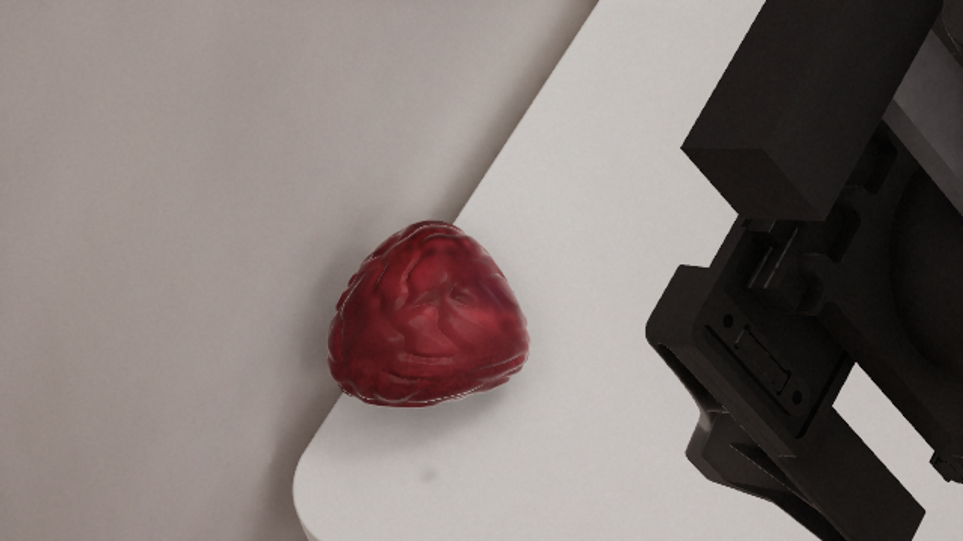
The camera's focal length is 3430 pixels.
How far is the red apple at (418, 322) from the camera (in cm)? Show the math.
Real size ≈ 7.1 cm
Endpoints: (328, 368), (506, 279)
Size in pixels = √((506 - 328)² + (368 - 279)²) = 199 px
Depth = focal length × real size / size in pixels = 3430 × 7.1 / 199 = 122.4 cm
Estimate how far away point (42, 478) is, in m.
1.110
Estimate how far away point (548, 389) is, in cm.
125.0
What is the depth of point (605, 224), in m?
1.282
